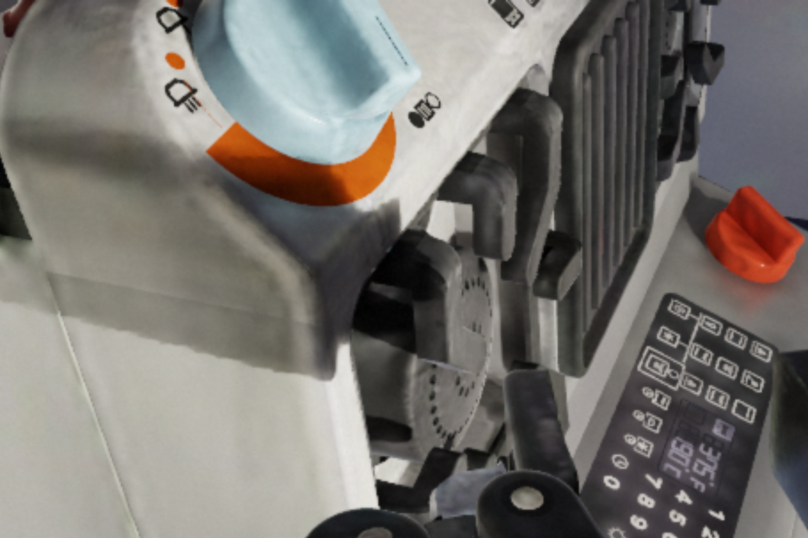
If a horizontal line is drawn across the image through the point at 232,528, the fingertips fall above it.
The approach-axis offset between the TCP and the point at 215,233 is 1.3 inches.
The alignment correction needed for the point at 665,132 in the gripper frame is 2.5 inches to the right and 0.8 inches down.
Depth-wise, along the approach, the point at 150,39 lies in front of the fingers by 1.9 inches.
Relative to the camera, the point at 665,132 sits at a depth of 17.3 inches.
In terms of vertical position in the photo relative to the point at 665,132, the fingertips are further down.
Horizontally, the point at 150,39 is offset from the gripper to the left.
